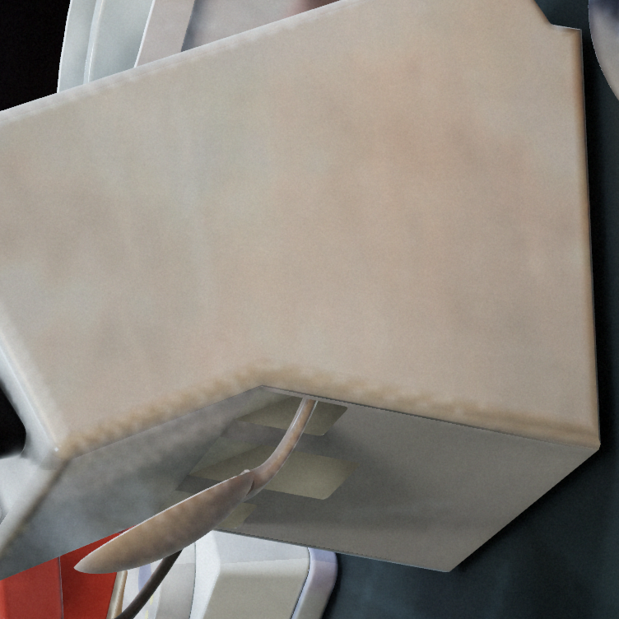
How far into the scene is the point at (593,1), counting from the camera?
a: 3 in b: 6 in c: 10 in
c
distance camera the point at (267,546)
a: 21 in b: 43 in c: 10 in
a
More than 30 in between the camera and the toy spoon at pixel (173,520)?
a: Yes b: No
b
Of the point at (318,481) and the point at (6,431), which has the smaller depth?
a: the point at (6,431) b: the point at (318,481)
a
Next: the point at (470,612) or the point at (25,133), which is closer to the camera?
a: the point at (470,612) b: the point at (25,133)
b
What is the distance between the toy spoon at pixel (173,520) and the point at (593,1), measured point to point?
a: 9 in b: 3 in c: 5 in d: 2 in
c
